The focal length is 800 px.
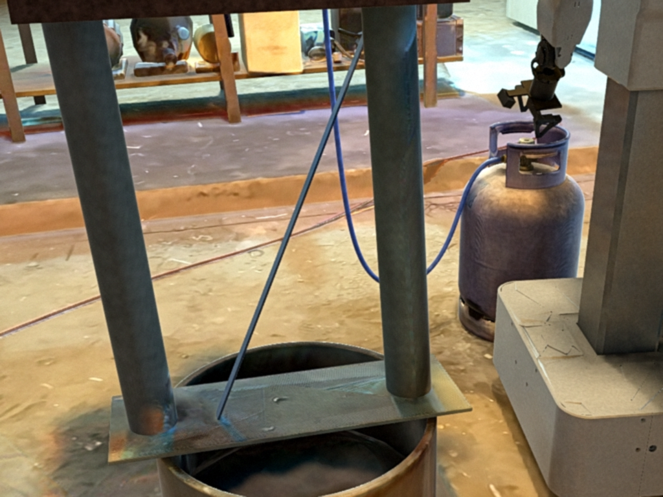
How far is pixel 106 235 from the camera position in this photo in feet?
3.970

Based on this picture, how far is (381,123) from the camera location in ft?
4.100

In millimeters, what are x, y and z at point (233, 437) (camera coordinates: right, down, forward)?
(-164, 315, 1341)

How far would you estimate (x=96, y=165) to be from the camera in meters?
1.168

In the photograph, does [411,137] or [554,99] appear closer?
[411,137]

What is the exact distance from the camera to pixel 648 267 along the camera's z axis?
1467mm

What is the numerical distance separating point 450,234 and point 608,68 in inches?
28.72

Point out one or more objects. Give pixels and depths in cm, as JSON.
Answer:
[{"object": "blue gas hose", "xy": [339, 155], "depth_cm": 177.1}]

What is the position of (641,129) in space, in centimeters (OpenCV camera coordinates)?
(52.0, -20.1, 135.0)

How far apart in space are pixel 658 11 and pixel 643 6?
1.00 inches

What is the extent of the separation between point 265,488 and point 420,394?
1.121 feet

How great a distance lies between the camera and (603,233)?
1.478 metres

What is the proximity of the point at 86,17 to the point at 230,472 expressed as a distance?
2.971 ft

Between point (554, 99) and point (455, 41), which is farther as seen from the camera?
point (455, 41)

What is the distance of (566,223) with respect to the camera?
1921 millimetres

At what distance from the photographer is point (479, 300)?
2044mm

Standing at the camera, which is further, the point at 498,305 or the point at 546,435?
the point at 498,305

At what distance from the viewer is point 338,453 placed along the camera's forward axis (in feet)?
5.192
